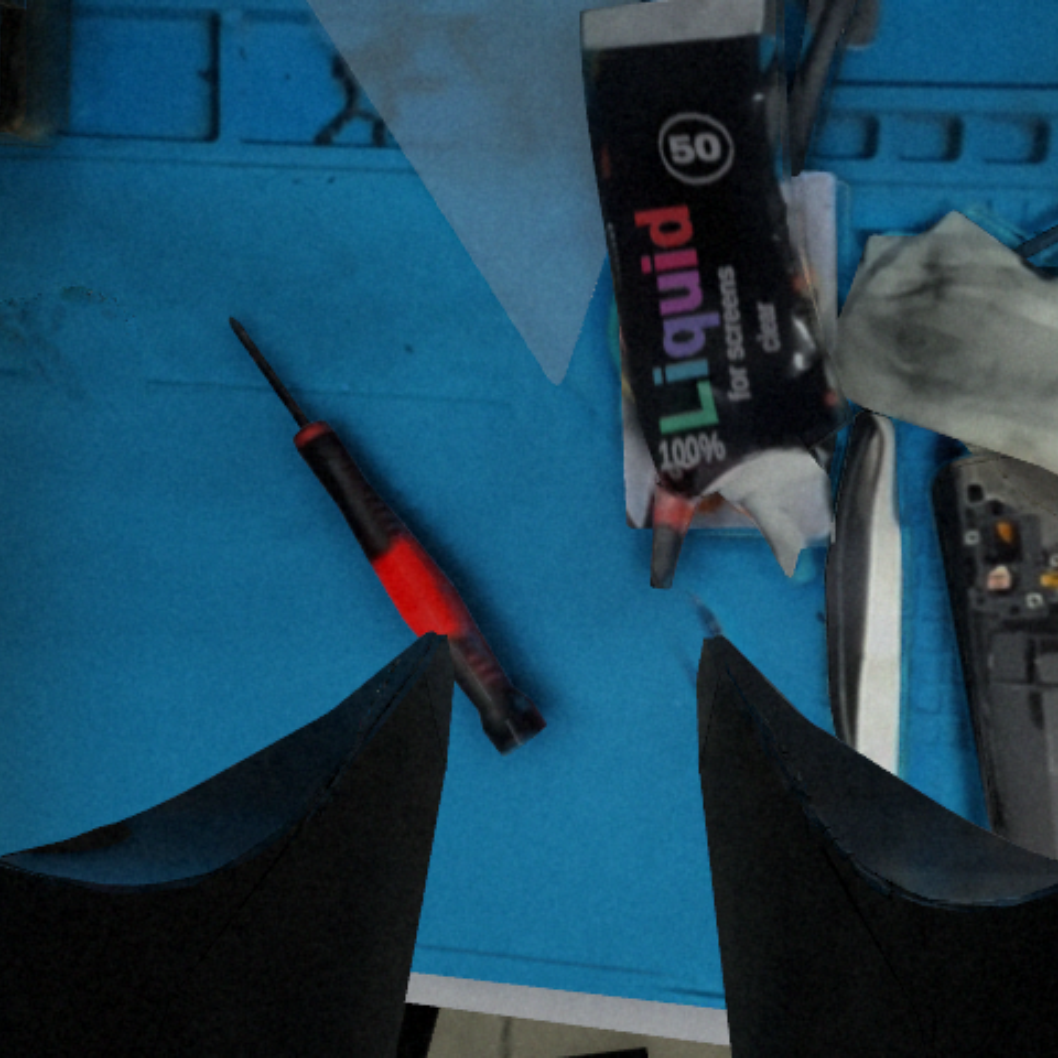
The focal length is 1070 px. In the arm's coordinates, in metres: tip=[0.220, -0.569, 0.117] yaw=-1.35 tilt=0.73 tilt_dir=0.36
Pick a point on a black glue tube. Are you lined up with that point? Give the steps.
Black glue tube: pixel (754, 338)
Spot straight below the gripper: (653, 500)
Gap right in the picture: about 0.025 m
Gap up in the picture: about 0.043 m
Picture right, in the arm's axes = (cos(yaw), sin(yaw)) = (cos(-1.35), sin(-1.35)) = (0.219, -0.976)
Picture up, in the arm's axes = (-sin(yaw), cos(yaw)) = (0.976, 0.219)
Move = gap right * picture right + gap up * picture up = 0.025 * (0.219, -0.976) + 0.043 * (0.976, 0.219) = (0.047, -0.015) m
Goal = tip + move = (0.220, -0.569) + (0.047, -0.015) = (0.267, -0.584) m
Length of the move = sqrt(0.047^2 + (-0.015)^2) = 0.049 m
Lined up (within 0.02 m)? 0.049 >= 0.02, so no
